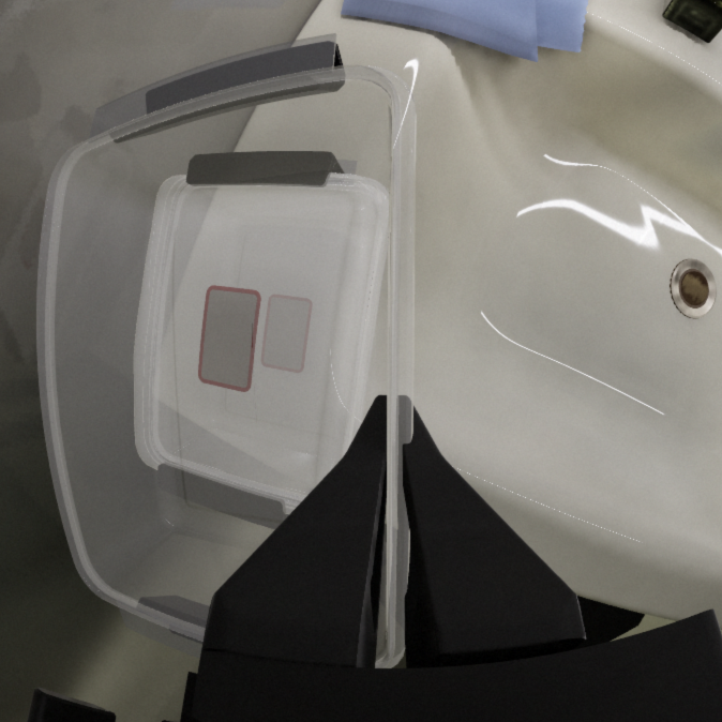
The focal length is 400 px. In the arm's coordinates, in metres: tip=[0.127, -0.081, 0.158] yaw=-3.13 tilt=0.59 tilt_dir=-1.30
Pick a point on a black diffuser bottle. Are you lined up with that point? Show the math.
Black diffuser bottle: at (675, 6)
Going straight down, the gripper lands at: (432, 354)
Offset right in the picture: about 0.185 m
Offset up in the picture: about 0.267 m
Picture right, in the arm's axes = (cos(yaw), sin(yaw)) = (cos(-3.13), sin(-3.13)) = (-1.000, -0.012)
Picture up, in the arm's axes = (-sin(yaw), cos(yaw)) = (0.012, -1.000)
Move = offset right * picture right + offset up * picture up = 0.185 * (-1.000, -0.012) + 0.267 * (0.012, -1.000) = (-0.182, -0.269) m
Target = tip + move = (0.127, -0.081) + (-0.182, -0.269) = (-0.055, -0.350) m
Length of the move = sqrt((-0.182)^2 + (-0.269)^2) = 0.325 m
Lined up (within 0.02 m)? 0.325 >= 0.02, so no
